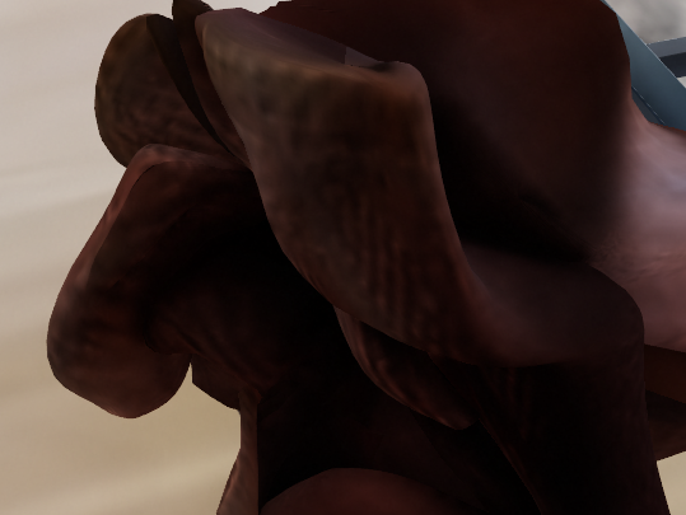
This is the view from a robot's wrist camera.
- Measure the surface at (644, 314) to the surface at (631, 482), straight line. [inches]
- ~1.4 inches.
- Is the surface at (575, 469) further away from the camera than the surface at (49, 238)?
- No.
- Please tell me the depth of the surface at (178, 71) as seen from the camera. [inches]
- ~3.5 inches.
- Distance of the surface at (644, 314) from the lens (inches)?
- ~4.1 inches.
